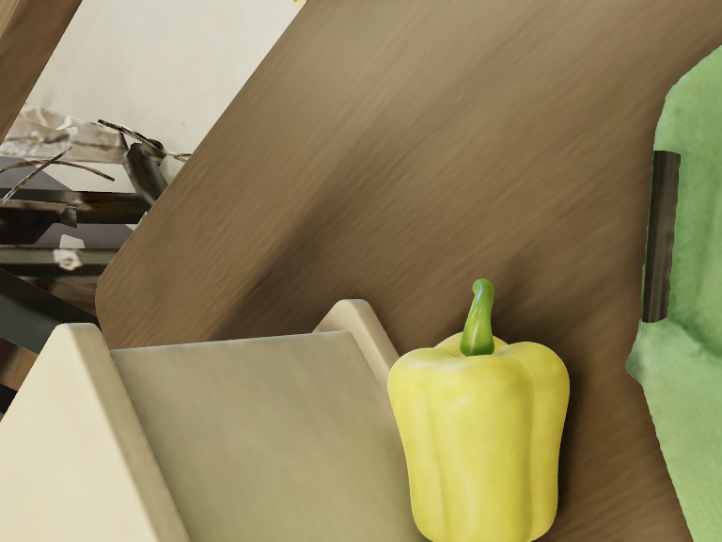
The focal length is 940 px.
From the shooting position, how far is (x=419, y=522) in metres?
0.266

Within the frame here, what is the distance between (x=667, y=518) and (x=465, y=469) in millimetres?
56

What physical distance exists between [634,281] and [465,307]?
0.200ft

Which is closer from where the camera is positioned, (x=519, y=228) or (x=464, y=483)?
(x=464, y=483)

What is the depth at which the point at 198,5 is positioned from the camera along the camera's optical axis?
1.627m

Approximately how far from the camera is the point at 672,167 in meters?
0.238

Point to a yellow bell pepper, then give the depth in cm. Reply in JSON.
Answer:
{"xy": [496, 471], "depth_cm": 24.8}

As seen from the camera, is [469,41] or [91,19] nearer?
[469,41]

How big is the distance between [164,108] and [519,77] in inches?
58.71

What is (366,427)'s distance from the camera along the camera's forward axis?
0.296 meters

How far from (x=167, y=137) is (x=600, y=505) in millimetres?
1518

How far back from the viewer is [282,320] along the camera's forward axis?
14.39 inches

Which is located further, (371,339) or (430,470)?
(371,339)

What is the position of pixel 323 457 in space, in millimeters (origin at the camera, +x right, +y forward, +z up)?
(-11, 278, -55)

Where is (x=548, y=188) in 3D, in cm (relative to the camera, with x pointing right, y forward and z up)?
(5.6, 27.6, 2.4)

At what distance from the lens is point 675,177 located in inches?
9.36

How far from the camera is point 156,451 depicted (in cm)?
24.8

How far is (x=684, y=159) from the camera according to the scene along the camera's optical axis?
23.6 centimetres
